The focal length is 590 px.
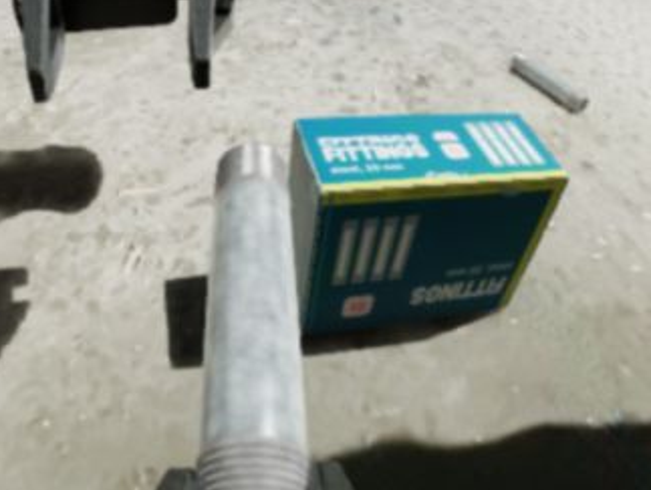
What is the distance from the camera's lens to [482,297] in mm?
354

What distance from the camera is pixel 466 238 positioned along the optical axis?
309 millimetres

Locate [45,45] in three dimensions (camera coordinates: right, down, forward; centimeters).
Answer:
(-9.0, -6.5, 16.7)

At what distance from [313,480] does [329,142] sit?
0.218 metres

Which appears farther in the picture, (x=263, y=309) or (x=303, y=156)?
(x=303, y=156)

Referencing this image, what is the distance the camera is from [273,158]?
15.0 cm

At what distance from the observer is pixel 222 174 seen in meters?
0.145

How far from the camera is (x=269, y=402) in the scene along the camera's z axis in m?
0.096

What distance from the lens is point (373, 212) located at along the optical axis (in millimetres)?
277

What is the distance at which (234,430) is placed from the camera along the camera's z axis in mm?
92

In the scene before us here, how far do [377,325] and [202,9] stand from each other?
8.73 inches

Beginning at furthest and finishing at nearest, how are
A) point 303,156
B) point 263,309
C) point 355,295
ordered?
1. point 355,295
2. point 303,156
3. point 263,309

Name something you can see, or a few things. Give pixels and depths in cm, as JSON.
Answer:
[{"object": "blue cardboard box", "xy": [448, 204], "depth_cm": 28.6}]

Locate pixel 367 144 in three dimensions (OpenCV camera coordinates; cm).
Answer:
(2.2, -5.0, 29.2)

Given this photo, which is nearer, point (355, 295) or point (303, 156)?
point (303, 156)

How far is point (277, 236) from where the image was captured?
0.128 meters

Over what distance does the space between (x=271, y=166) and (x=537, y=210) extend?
0.207m
